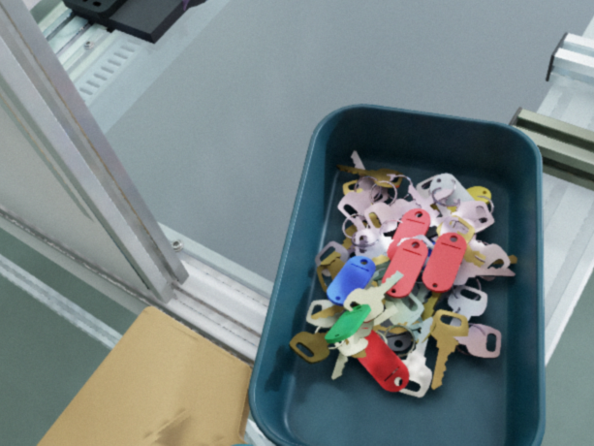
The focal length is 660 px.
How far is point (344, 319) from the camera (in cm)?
43.0
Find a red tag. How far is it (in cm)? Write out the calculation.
Pixel: (443, 273)
Endpoints: (430, 256), (459, 268)
Size in pixels = √((459 - 430)² + (268 - 256)²) = 31 px
Physical size ≈ 2.1 cm
Distance from the camera = focal length × physical size / size in pixels = 660 × 2.1 / 31 = 44.7 cm
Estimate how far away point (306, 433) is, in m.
0.43
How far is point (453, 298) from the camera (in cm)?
45.6
